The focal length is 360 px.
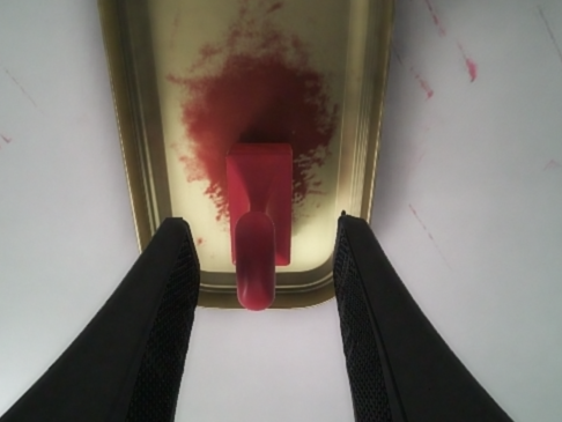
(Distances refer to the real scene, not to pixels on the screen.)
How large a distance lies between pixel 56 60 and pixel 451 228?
0.157 metres

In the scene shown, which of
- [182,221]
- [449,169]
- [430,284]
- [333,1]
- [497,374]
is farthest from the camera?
[497,374]

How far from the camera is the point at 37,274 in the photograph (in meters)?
0.152

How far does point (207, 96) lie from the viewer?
0.403 ft

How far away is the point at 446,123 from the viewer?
12.9 cm

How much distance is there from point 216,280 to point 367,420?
0.092 meters

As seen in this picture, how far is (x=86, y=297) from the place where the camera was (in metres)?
0.157

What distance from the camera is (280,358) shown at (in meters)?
0.173

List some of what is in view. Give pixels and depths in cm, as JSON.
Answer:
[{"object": "red stamp", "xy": [251, 214], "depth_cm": 8.6}]

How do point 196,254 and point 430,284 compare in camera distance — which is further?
point 430,284

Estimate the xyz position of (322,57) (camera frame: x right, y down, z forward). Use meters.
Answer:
(0.013, -0.050, 0.118)

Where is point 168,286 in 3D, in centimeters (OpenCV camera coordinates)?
(-2.3, 1.5, 7.3)

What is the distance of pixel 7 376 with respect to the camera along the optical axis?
0.175m

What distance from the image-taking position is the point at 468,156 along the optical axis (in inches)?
5.29

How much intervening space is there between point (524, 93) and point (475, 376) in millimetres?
134

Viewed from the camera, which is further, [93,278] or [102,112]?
[93,278]

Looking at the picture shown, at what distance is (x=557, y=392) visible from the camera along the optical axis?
0.185 meters

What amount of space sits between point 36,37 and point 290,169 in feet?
0.305
